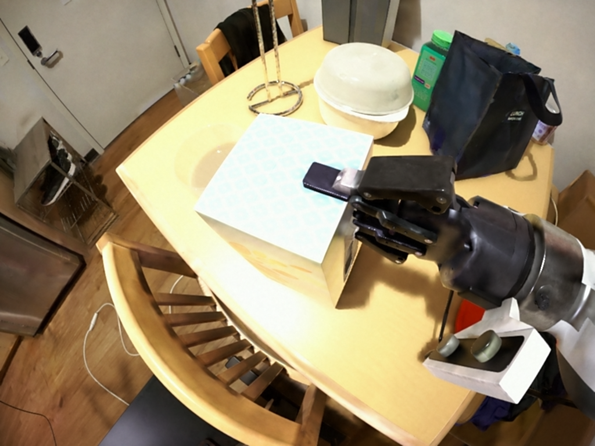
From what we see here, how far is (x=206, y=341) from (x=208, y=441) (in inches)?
7.54

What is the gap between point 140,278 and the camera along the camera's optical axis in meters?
0.380

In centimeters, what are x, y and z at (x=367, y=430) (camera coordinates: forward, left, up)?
(88.5, -31.5, -93.3)

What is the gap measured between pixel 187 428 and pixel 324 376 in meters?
0.280

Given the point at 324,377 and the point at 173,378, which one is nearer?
the point at 173,378

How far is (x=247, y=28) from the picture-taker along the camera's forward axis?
0.648 meters

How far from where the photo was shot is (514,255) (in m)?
0.127

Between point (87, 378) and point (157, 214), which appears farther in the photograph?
point (87, 378)

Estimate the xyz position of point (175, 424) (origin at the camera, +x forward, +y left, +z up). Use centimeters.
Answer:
(34.2, 22.6, -37.3)

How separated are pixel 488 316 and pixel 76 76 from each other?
6.912 ft

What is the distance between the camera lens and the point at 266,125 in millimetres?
236

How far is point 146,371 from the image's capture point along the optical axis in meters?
1.019

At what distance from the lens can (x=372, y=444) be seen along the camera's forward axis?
2.790 ft

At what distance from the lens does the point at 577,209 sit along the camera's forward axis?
0.406 metres

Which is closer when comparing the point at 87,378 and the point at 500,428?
the point at 500,428

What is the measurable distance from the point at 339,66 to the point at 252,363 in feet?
1.925

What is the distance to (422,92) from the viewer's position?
1.656 feet

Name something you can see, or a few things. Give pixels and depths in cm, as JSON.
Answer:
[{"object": "metal paper towel holder", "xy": [279, 84], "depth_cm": 53.6}, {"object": "shoe", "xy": [59, 178], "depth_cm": 94.2}, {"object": "tissue box", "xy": [313, 266], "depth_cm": 18.4}, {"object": "wooden chair", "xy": [147, 331], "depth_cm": 30.0}, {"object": "white domed lid", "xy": [358, 76], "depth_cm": 39.3}, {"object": "navy tote bag", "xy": [467, 115], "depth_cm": 35.6}]
